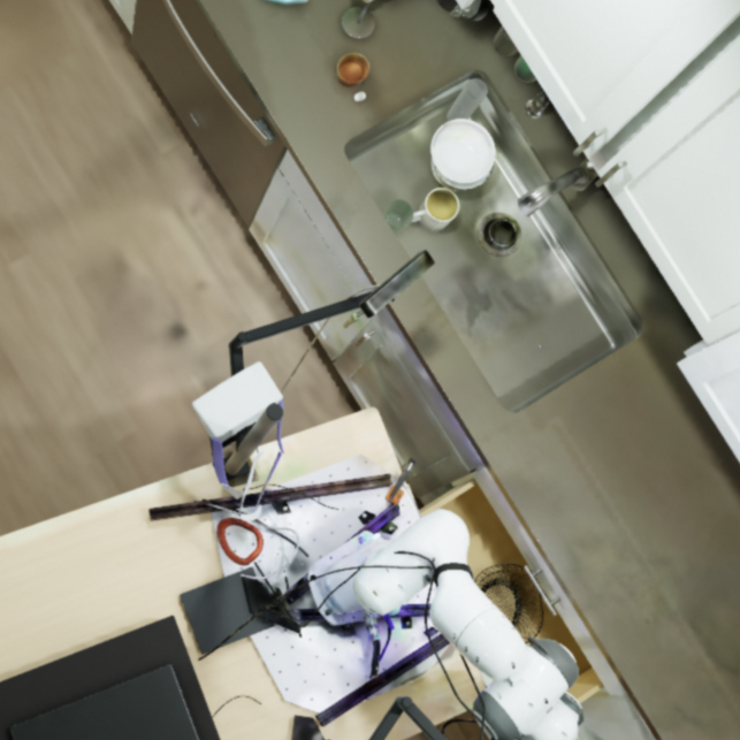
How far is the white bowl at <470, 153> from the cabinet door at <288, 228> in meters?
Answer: 0.53m
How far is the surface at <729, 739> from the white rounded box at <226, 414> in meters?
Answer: 1.34m
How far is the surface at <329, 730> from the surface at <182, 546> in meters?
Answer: 0.50m
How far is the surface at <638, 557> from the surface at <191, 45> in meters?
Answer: 1.53m
